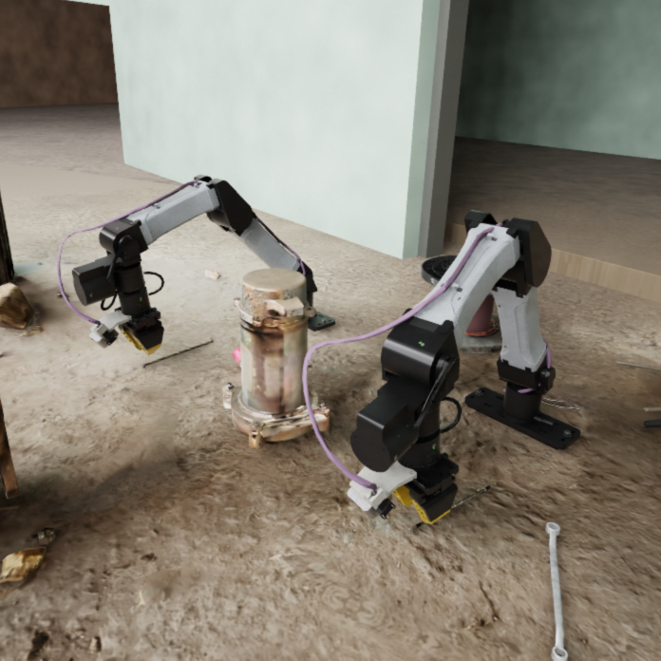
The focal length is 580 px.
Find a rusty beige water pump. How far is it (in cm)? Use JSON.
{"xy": [263, 321], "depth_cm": 86.2}
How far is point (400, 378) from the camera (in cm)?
70.0
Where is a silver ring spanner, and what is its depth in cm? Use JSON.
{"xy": [559, 647], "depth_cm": 63.0}
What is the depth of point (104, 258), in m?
1.116
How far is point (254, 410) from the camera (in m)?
0.935
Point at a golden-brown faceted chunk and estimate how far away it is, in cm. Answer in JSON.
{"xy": [9, 299], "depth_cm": 143.9}
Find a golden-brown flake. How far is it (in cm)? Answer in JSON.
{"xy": [15, 572], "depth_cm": 70.3}
